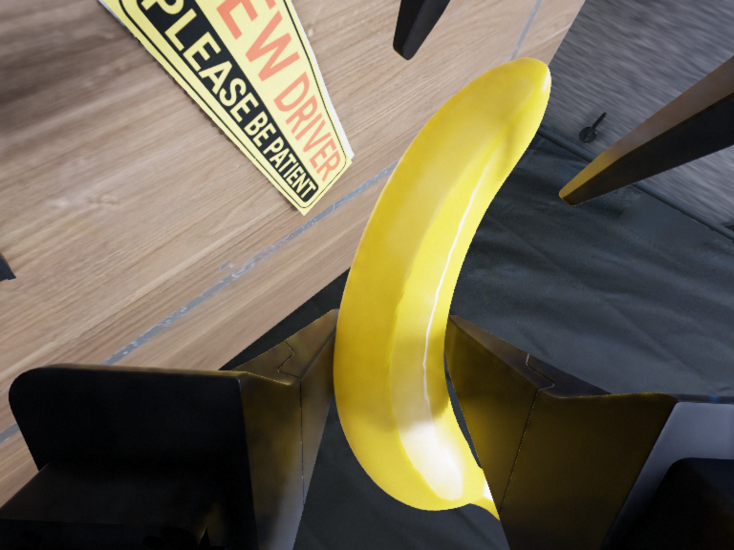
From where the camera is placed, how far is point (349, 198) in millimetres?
485

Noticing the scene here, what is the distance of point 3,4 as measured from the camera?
0.139 m

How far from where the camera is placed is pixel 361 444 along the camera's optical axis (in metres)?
0.087

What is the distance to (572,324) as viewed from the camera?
677mm

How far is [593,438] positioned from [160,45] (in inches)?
10.84

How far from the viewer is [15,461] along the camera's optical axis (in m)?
0.371

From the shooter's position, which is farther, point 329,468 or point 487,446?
point 329,468

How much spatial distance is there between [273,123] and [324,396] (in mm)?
277

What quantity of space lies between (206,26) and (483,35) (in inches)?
15.77

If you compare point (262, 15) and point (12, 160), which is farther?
point (262, 15)

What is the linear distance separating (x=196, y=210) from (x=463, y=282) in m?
0.587

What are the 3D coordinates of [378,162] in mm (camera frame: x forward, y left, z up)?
(472, -19, 179)

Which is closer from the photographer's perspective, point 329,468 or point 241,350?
point 329,468

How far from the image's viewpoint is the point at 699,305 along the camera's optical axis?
0.698 m

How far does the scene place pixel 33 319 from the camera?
25.8 centimetres

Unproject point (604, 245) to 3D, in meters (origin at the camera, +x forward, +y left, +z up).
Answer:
(0.768, -0.616, 0.076)

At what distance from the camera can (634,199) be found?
0.828 m

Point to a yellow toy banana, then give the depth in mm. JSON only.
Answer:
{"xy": [452, 158], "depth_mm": 85}
